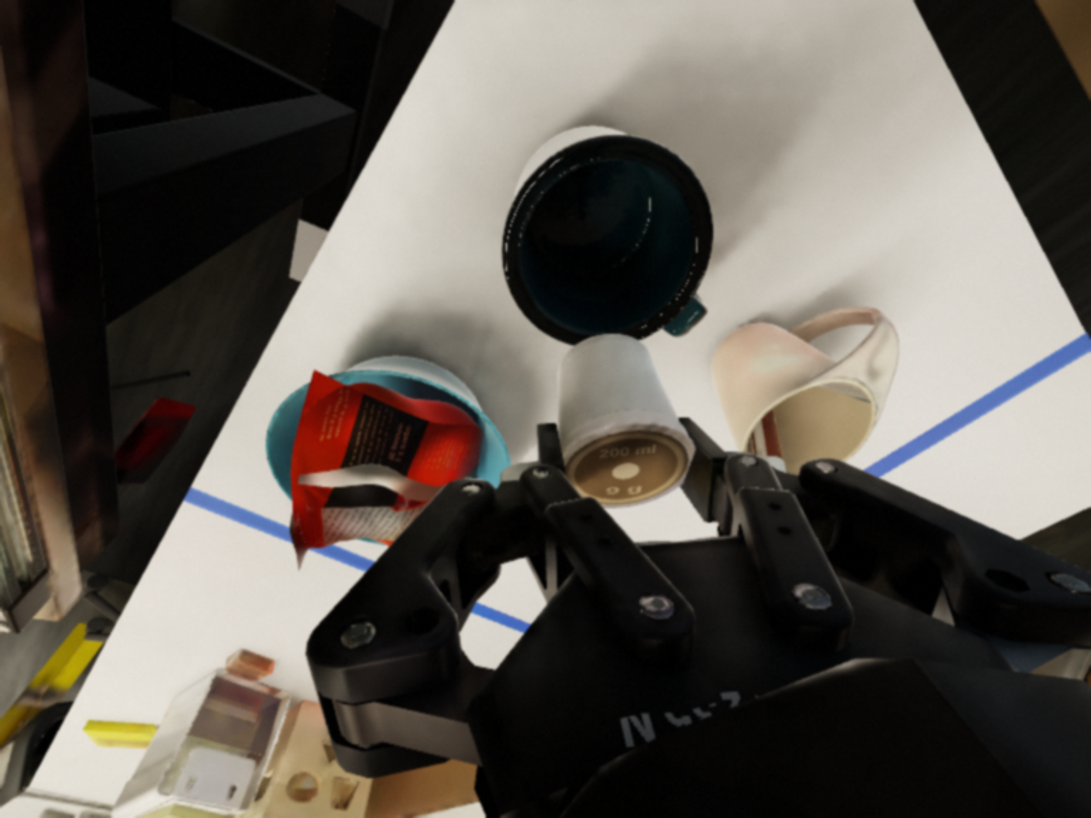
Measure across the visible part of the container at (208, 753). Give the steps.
Physical span ≈ 16.1 cm
Edges: (154, 735), (261, 779)
Apparent span = √((261 - 154)² + (779 - 735)²) = 116 px
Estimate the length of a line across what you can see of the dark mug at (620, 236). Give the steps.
Physical span ≈ 10.1 cm
Edges: (502, 236), (712, 236)
Apparent span = 712 - 502 = 210 px
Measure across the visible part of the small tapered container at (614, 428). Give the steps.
Physical span ≈ 6.2 cm
Edges: (574, 345), (649, 501)
Apparent span = √((649 - 574)² + (501 - 345)²) = 173 px
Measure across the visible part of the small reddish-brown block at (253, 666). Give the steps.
Physical span ≈ 5.8 cm
Edges: (228, 657), (271, 673)
Apparent span = √((271 - 228)² + (673 - 657)²) = 46 px
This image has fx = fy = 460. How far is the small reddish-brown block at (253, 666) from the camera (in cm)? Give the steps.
Depth = focal length × physical span / apparent span = 460 × 5.8 / 46 = 58.0 cm
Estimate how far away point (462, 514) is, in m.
0.108
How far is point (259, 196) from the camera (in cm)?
54.0
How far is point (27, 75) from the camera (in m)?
0.232
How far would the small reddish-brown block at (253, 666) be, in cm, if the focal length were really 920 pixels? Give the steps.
Depth = focal length × physical span / apparent span = 920 × 5.8 / 46 = 116.0 cm
